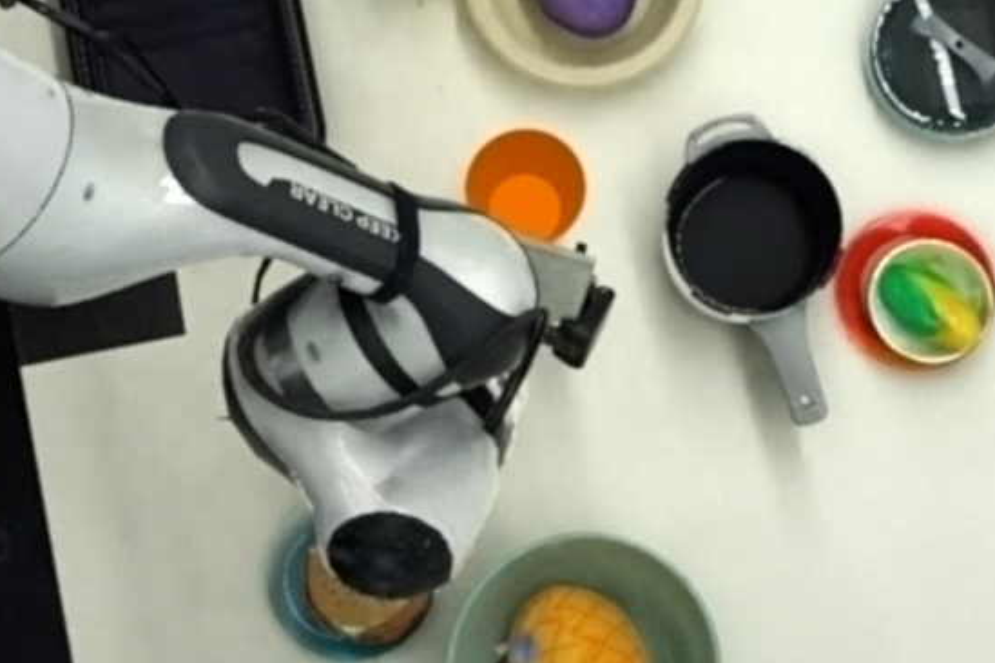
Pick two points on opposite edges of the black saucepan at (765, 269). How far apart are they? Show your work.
True size: about 10.9 cm
Edge pixels: (665, 259), (831, 276)
Apparent size = sqrt((831 - 665)^2 + (276 - 259)^2) = 167 px
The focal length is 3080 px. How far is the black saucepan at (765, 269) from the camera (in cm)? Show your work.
Depth = focal length * true size / apparent size = 3080 * 10.9 / 167 = 201.0 cm
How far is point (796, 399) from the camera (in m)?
1.944
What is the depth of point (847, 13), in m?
2.088
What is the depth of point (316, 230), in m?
1.557
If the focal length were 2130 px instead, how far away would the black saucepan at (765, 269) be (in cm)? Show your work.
Depth = focal length * true size / apparent size = 2130 * 10.9 / 167 = 139.0 cm
